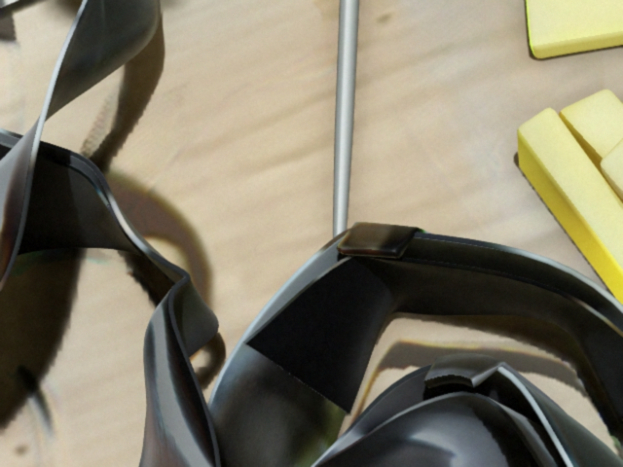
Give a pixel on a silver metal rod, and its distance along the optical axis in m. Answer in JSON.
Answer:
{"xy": [343, 176], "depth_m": 0.516}

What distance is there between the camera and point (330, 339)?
1.497ft

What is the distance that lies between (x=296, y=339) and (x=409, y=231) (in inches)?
1.68

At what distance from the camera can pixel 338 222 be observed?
1.670ft

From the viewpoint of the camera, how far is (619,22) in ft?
1.692

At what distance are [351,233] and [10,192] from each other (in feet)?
0.295

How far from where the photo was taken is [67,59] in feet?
1.471

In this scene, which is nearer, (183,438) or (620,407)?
(183,438)

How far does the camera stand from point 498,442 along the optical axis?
451 millimetres

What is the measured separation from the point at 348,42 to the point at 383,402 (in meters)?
0.144

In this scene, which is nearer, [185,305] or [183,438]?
[183,438]

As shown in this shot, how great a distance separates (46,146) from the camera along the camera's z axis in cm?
48.0

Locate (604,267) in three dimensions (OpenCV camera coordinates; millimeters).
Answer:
(83, 10, 475)

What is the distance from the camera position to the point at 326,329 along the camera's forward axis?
45.3 cm

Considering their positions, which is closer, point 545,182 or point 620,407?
point 620,407

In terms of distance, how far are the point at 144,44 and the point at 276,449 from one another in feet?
0.472

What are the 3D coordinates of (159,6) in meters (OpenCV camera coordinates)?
(-0.051, -0.075, 0.557)

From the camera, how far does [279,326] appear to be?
44.2cm

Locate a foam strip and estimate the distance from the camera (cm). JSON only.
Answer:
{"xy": [592, 212], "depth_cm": 46.9}
